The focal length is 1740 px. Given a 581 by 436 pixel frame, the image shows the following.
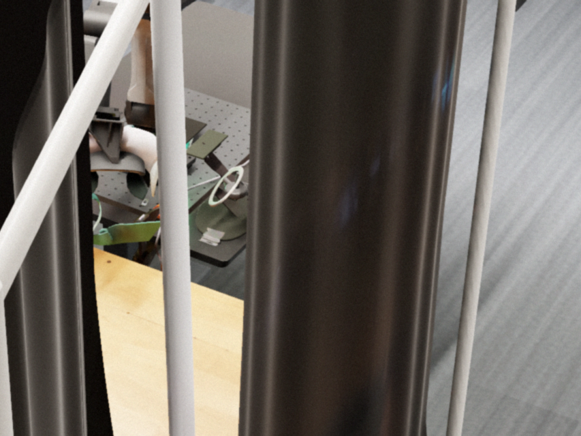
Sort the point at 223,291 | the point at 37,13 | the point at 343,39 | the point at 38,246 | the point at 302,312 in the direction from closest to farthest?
the point at 38,246
the point at 37,13
the point at 343,39
the point at 302,312
the point at 223,291

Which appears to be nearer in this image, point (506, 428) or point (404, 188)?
point (404, 188)

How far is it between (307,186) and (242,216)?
3.393 feet

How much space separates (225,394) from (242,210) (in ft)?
1.875

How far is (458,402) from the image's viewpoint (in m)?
3.420

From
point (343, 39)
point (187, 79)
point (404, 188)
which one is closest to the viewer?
point (343, 39)

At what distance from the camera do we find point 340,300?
282.4cm

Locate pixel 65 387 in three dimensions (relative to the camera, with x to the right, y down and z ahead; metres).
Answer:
(-0.251, 0.190, 1.943)

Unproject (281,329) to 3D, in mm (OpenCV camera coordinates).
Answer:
(-13, 166, 2601)

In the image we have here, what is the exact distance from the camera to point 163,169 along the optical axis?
192.4cm

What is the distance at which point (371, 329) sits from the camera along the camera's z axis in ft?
9.859

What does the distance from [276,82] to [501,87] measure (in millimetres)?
861

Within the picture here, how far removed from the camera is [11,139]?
225.8cm

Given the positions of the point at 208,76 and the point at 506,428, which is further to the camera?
the point at 506,428

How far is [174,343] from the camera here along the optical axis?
2.061 m

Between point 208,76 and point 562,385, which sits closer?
point 208,76

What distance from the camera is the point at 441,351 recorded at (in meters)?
4.555

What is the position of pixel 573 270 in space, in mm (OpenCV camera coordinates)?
(788, 147, 4866)

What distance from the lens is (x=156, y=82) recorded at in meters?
1.864

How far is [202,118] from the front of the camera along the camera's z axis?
383.1 cm

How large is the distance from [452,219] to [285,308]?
98.62 inches

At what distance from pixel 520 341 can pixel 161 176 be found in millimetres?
2799

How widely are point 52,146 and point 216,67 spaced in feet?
8.626
